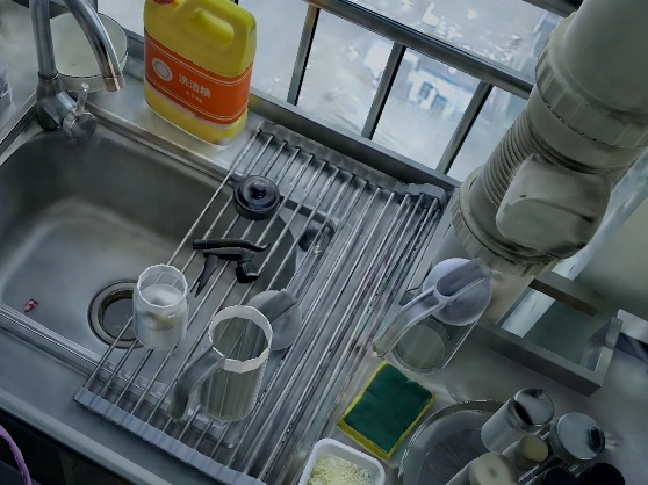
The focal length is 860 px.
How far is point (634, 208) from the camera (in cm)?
100.8
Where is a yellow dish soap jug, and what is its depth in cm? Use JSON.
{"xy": [223, 34], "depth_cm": 103.8}
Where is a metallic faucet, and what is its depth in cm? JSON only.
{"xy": [56, 100], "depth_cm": 112.5}
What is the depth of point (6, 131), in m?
1.159
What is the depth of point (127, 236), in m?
1.309
